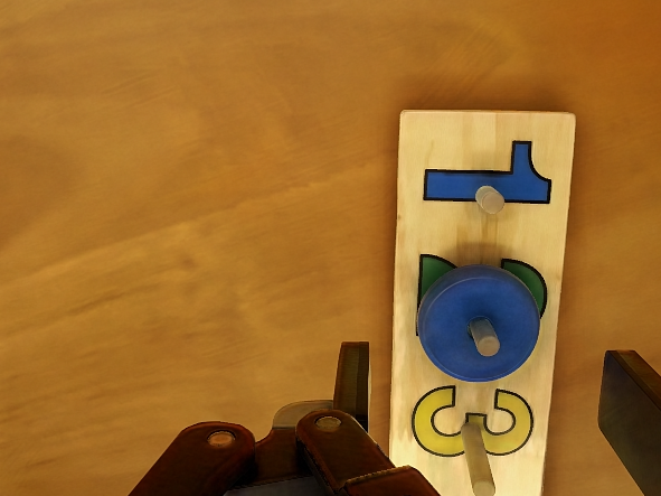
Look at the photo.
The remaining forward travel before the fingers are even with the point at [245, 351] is 6 cm.
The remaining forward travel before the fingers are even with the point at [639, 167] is 6 cm.
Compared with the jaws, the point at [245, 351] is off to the left.
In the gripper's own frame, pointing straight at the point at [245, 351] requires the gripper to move down.
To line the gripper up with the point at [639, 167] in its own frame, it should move 6 cm right and 5 cm up.
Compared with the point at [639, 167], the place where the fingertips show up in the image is lower.
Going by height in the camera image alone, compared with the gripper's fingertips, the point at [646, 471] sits lower.
